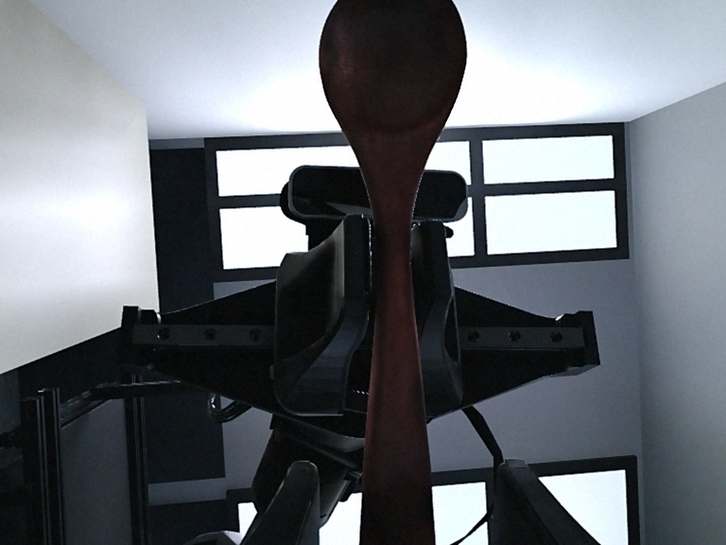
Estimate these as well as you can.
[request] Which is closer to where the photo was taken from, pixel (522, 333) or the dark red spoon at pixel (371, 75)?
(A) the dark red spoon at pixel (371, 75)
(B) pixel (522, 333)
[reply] (A) the dark red spoon at pixel (371, 75)
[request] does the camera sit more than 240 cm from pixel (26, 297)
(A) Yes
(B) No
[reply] (B) No
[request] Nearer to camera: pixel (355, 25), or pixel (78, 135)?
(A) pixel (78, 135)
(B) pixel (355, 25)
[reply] (B) pixel (355, 25)
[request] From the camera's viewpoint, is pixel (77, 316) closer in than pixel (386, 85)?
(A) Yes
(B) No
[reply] (B) No
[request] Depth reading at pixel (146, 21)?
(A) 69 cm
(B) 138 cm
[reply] (B) 138 cm
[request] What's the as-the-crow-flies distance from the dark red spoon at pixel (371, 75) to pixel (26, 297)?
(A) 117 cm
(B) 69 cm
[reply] (A) 117 cm
